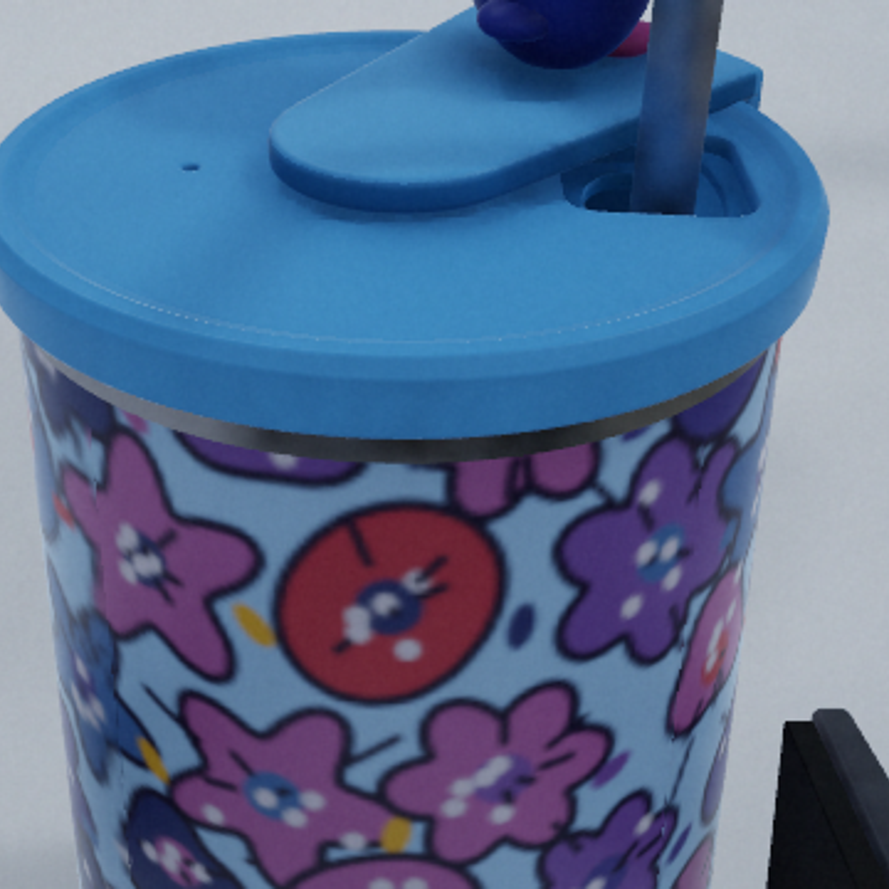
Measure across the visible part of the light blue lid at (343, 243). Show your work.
Actual span ≈ 7.5 cm
Endpoints: (0, 304), (812, 162)
Apparent span = √((812 - 0)² + (304 - 162)²) = 824 px
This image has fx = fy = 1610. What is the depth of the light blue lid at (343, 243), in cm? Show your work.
Distance from the camera = focal length × actual span / apparent span = 1610 × 7.5 / 824 = 14.7 cm
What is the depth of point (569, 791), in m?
0.148
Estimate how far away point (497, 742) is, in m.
0.142
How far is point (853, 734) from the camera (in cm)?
16.8
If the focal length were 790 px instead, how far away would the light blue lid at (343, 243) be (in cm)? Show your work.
Distance from the camera = focal length × actual span / apparent span = 790 × 7.5 / 824 = 7.2 cm
